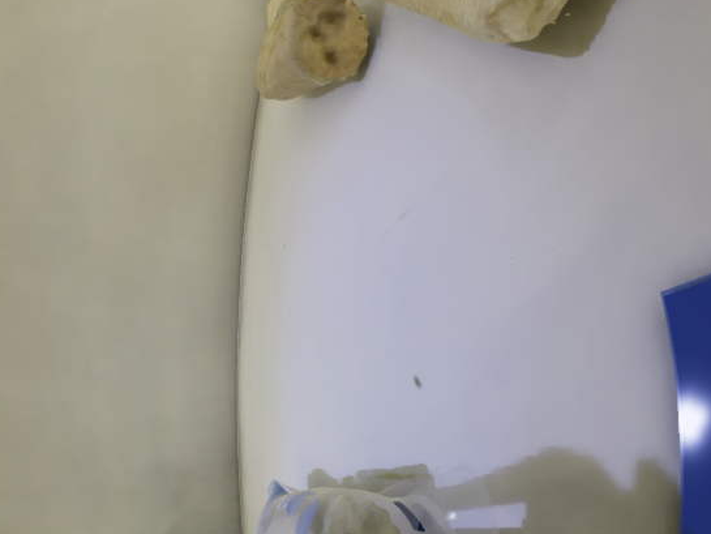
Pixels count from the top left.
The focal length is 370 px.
Question: Give me the depth of the spot at (283, 293). (in m)
Answer: 0.34 metres

Question: Find the distance between the spot at (81, 374) and the camera. (in m)
Answer: 0.45 metres

Question: what depth is the tan cylindrical chunk @ (332, 46) at
(in m)
Answer: 0.20 metres

Question: From this vantage point, how far off is the spot at (60, 494), in m?
Answer: 0.42 metres

Question: How far from the camera would you say the spot at (103, 236) is, in m?
Answer: 0.46 metres

Question: I need to know if the spot at (37, 470) is closer than 0.2 metres to the camera.
Answer: No

Question: From the camera, how far is the spot at (16, 306), in m?
Answer: 0.39 metres

Question: Under 0.8 metres from the camera, the spot at (245, 222)?
Answer: Yes

